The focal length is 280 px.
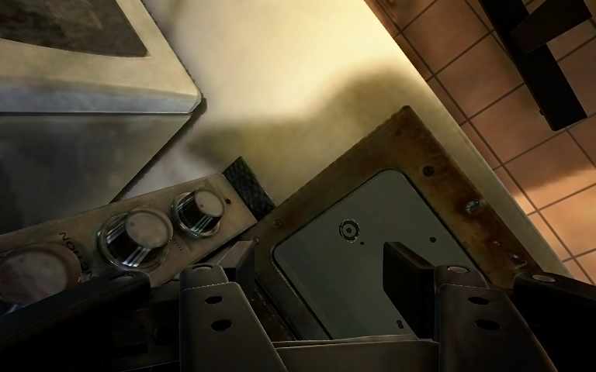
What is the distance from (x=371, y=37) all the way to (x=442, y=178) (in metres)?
0.140

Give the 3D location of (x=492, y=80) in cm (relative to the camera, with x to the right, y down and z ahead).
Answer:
(66.9, -36.2, 97.1)

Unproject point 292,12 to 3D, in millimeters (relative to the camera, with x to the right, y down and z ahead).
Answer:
(-5, -164, 266)

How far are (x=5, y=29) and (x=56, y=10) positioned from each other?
0.049 metres

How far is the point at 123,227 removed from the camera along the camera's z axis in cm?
17.5

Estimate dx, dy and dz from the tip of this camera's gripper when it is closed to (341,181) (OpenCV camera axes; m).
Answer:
(0.024, -0.038, 0.089)

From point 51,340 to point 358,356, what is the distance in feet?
0.182

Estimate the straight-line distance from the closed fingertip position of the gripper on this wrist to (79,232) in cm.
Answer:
15.1

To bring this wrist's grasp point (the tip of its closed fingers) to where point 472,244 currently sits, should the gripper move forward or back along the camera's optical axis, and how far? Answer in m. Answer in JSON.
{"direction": "forward", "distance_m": 0.063}

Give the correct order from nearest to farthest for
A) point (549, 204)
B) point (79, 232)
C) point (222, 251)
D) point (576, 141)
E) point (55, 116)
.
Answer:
1. point (79, 232)
2. point (55, 116)
3. point (222, 251)
4. point (576, 141)
5. point (549, 204)

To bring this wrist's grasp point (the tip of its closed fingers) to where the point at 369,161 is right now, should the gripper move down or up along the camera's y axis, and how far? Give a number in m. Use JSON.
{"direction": "up", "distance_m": 0.053}

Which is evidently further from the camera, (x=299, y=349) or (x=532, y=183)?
(x=532, y=183)

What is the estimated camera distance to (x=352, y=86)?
0.260 meters

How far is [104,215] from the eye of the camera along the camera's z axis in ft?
0.628

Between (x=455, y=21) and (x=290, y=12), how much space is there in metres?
0.982

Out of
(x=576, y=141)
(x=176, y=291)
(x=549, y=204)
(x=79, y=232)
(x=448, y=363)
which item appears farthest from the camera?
(x=549, y=204)

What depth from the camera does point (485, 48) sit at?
958mm

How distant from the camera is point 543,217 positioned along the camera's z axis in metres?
1.003

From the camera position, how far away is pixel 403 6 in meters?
1.021

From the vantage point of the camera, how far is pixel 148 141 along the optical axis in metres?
0.306

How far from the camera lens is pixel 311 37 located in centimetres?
26.5

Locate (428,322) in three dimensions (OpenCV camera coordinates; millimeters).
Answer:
(39, 40, 83)

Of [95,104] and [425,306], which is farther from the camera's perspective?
[95,104]

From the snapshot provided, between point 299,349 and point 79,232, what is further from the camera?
point 79,232

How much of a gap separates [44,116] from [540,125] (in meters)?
1.253

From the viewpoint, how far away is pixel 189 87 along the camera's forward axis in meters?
0.288

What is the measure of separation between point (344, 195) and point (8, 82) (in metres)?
0.214
